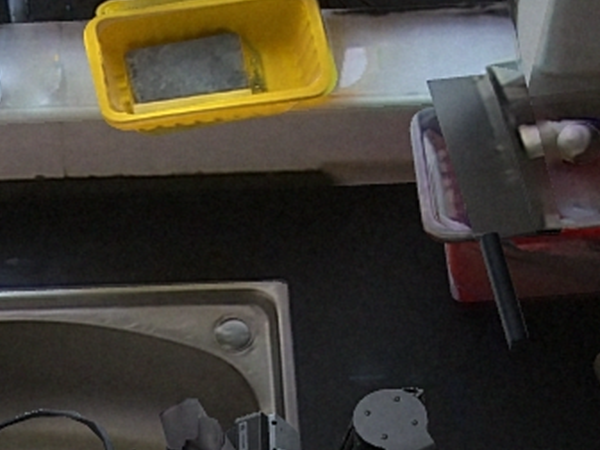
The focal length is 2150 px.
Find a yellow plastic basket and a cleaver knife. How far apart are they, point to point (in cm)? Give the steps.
Yellow plastic basket: at (272, 13), depth ≈ 202.3 cm
Cleaver knife: at (497, 183), depth ≈ 191.6 cm
Difference in the image plane ≈ 25.4 cm
Depth difference = 202.3 - 191.6 = 10.7 cm
Distance = sqrt(difference in the image plane^2 + depth difference^2) = sqrt(25.4^2 + 10.7^2) = 27.6 cm
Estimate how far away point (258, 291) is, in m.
2.07
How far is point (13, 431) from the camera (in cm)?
220.1
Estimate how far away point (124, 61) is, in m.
2.02
